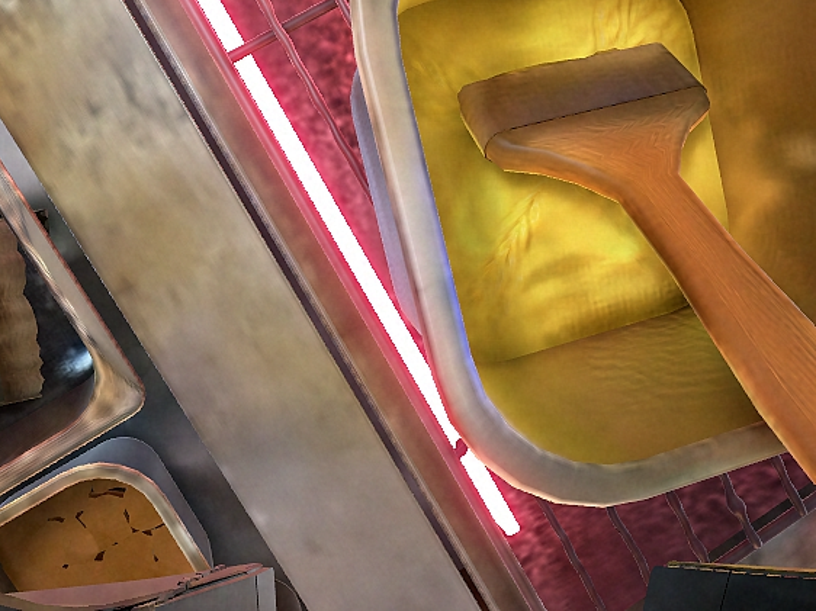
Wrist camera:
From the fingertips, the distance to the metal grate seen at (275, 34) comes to 0.188 m.
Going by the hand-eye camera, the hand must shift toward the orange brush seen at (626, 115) up.
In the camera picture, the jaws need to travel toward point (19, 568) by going down.
